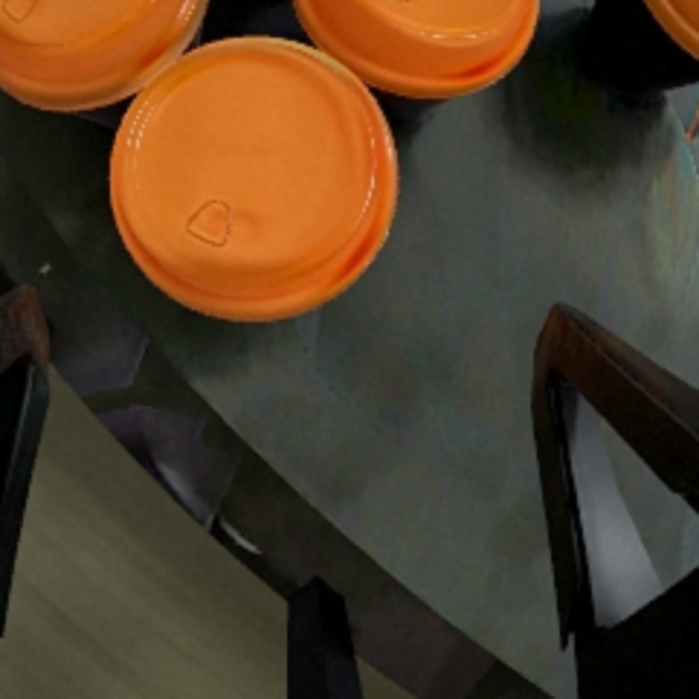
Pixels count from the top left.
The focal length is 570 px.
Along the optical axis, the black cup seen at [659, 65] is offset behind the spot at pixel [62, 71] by 6.2 cm.
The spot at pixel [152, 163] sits 14.2 cm from the camera.
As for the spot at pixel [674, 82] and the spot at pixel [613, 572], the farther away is the spot at pixel [674, 82].
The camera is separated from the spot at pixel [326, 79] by 14.8 cm.
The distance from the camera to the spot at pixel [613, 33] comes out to 21.4 cm.
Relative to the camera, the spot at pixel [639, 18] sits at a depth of 18.8 cm.
